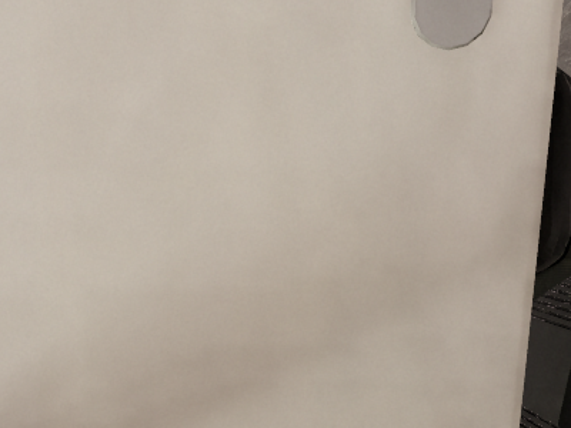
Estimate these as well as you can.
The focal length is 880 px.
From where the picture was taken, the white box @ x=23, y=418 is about 78mm away.
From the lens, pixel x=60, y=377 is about 78mm away.
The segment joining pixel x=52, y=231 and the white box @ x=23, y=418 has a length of 18mm.
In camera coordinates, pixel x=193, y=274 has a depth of 77mm.
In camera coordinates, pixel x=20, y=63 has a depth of 70mm.
